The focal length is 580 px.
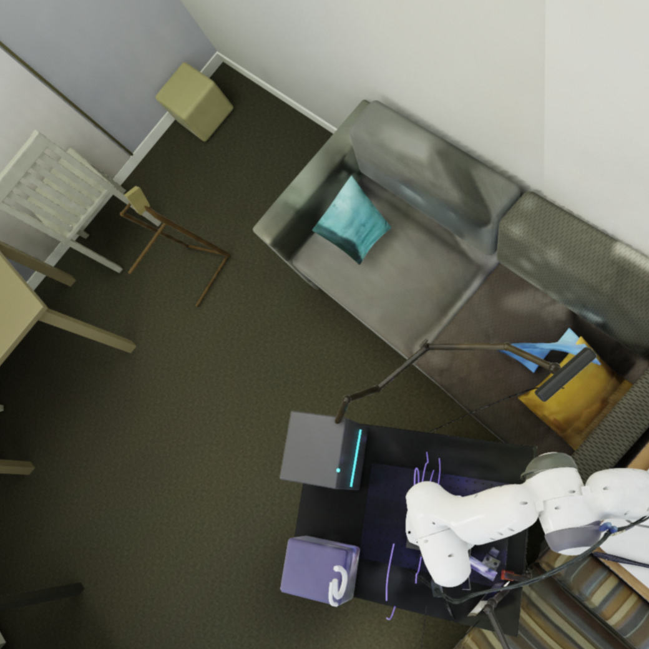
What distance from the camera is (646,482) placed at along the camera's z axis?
3.980ft

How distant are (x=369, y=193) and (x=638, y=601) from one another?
1794 millimetres

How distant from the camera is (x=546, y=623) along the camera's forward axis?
1896 mm

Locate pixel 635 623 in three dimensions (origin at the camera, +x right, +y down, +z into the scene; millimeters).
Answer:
(907, 869, 1658)

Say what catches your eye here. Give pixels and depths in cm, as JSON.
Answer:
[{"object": "teal cushion", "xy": [361, 218], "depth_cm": 234.0}, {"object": "computer", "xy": [312, 449], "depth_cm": 176.0}]

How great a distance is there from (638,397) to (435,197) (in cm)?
99.1

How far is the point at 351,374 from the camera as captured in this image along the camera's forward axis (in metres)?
2.84

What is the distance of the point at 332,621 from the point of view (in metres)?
2.55

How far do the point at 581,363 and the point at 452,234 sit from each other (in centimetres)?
105.5

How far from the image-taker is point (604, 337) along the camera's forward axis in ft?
6.79

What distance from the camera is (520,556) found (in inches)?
67.20

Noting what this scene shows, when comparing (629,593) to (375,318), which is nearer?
(629,593)

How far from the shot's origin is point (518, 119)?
1742mm

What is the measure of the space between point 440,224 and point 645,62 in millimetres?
1180

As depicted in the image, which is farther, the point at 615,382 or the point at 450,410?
the point at 450,410

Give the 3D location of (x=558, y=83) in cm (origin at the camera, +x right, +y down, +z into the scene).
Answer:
(57.7, -59.4, 145.0)

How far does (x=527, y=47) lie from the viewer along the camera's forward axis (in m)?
1.44

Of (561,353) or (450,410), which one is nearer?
(561,353)
